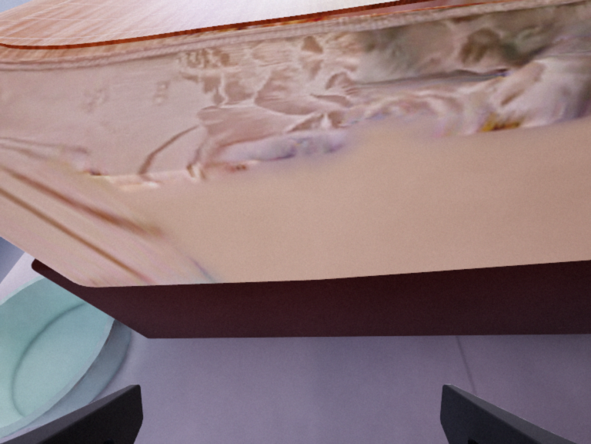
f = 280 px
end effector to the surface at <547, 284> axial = 25.8 cm
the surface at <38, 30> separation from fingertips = 37.1 cm
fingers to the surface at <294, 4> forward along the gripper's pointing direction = 16.3 cm
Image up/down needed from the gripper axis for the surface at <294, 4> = Up
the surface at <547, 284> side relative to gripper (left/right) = Right
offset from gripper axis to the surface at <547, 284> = 32.2 cm right, 5.8 cm down
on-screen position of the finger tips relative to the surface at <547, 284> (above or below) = Below
